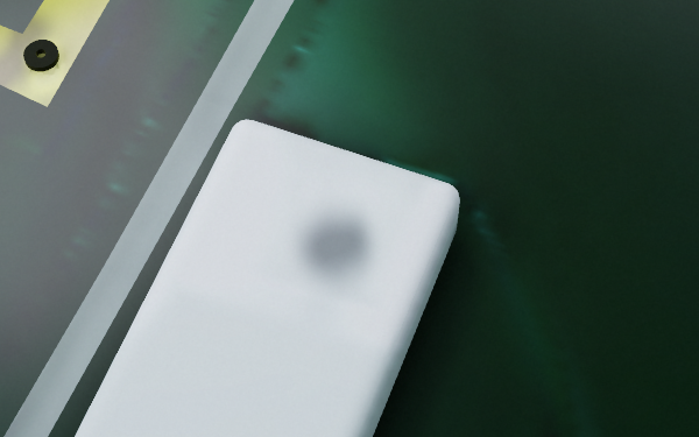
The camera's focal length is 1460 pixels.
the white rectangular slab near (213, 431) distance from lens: 36 cm.
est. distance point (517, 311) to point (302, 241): 6 cm.
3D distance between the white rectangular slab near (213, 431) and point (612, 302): 12 cm.
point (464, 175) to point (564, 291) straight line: 5 cm.
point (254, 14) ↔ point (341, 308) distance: 12 cm.
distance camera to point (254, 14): 46 cm.
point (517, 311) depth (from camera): 40 cm.
